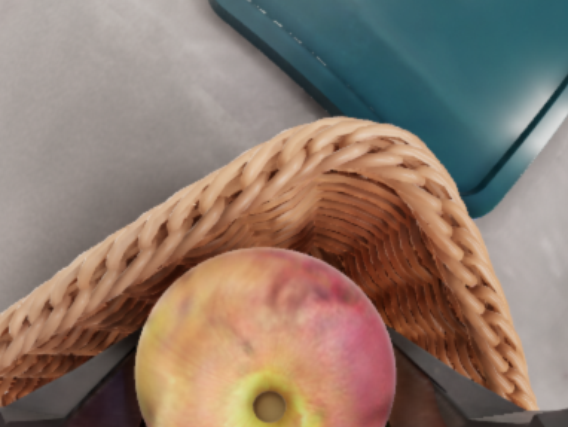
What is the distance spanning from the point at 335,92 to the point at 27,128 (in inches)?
5.32

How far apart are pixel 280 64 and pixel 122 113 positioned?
6.8 centimetres

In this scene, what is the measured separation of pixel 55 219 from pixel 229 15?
114 mm

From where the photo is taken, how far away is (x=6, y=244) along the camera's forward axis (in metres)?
0.157

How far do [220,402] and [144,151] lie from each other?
0.369 feet

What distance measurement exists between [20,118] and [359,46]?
153mm

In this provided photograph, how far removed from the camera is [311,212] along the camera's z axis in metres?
0.128

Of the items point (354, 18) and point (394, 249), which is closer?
point (394, 249)

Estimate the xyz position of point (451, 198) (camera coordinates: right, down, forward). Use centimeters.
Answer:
(4.5, -0.5, 10.4)

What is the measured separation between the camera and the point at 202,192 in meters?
0.098

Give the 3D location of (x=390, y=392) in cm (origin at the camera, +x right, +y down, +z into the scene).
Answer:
(2.7, 4.3, 9.1)

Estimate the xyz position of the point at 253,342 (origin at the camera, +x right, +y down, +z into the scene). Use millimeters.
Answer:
(-6, 28, 84)

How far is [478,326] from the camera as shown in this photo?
104 mm

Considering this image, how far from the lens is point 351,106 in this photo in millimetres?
157

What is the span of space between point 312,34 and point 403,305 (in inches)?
4.43

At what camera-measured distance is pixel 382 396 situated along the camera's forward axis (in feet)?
0.288

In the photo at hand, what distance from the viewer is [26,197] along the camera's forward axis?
0.518 ft

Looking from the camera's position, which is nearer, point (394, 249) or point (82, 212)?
point (394, 249)

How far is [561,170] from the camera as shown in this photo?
171mm

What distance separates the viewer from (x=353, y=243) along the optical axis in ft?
0.468
